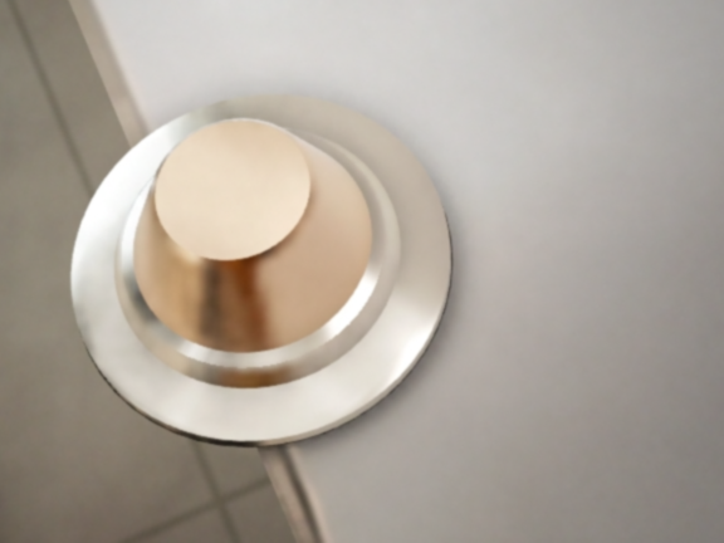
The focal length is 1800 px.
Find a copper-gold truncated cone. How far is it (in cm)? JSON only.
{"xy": [225, 326], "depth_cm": 19.9}
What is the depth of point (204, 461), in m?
0.983
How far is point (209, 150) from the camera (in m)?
0.200
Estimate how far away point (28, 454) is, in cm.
100.3
